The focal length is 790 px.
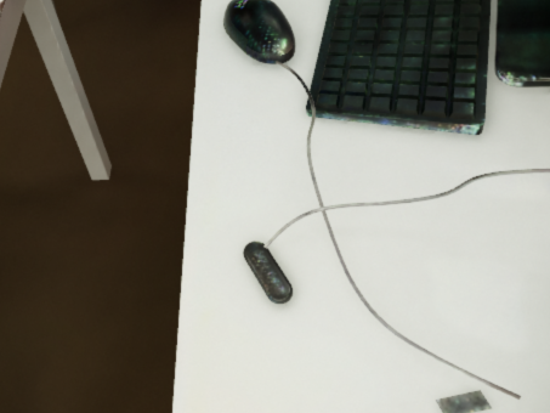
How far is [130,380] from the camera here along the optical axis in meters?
1.425

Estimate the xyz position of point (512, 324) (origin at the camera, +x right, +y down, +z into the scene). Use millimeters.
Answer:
(191, 95, 691)

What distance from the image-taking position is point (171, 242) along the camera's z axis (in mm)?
1583

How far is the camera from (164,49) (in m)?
1.890

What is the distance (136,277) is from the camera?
154.2cm

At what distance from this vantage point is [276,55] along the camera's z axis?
2.817 ft

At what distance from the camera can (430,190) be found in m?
0.768

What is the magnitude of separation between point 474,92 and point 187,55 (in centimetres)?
116.7

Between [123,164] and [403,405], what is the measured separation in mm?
1154

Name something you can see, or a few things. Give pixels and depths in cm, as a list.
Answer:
- mouse [255,38]: 86.1 cm

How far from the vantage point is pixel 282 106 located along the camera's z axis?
0.836 m

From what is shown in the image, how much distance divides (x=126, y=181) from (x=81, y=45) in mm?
455

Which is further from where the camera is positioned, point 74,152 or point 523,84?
point 74,152

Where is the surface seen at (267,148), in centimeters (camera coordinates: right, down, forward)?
(-0.8, -5.9, 80.6)

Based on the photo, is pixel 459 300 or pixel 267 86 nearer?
pixel 459 300

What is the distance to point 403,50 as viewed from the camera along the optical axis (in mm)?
851

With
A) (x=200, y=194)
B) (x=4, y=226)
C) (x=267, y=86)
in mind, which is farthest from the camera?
(x=4, y=226)

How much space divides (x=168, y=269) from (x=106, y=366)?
0.225m
